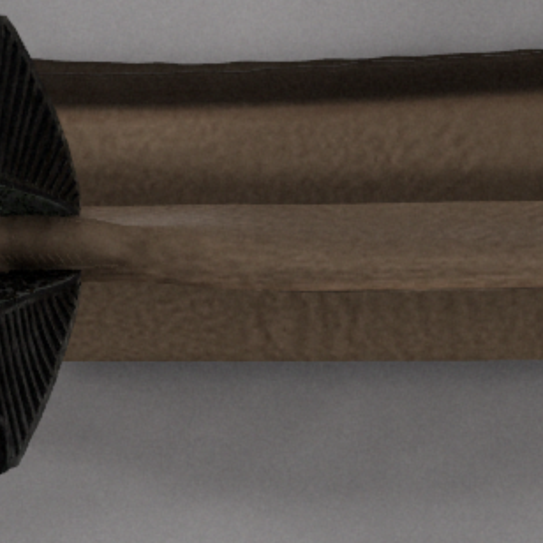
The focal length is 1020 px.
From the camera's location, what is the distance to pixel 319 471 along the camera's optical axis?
0.888 ft

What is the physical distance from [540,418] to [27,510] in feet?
0.47

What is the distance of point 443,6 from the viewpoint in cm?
26.8

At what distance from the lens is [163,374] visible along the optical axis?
0.28m

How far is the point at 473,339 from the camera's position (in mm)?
253

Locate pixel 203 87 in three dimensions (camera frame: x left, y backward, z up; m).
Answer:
(0.018, -0.278, 0.050)

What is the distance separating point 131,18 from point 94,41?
1.2 centimetres

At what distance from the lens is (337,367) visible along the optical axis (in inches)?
10.66

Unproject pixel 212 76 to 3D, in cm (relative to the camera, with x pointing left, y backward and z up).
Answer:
(1.6, -27.8, 5.3)

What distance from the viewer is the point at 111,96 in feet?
0.93

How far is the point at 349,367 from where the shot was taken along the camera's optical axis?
270 millimetres

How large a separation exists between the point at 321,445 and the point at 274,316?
0.125 ft

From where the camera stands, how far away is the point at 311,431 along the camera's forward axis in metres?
0.27

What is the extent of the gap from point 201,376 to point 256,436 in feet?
0.07

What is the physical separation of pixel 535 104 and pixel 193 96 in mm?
92

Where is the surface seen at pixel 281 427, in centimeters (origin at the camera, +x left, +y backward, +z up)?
(-0.3, -27.4, -4.2)

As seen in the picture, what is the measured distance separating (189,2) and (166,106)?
31 mm

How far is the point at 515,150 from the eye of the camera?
0.846ft
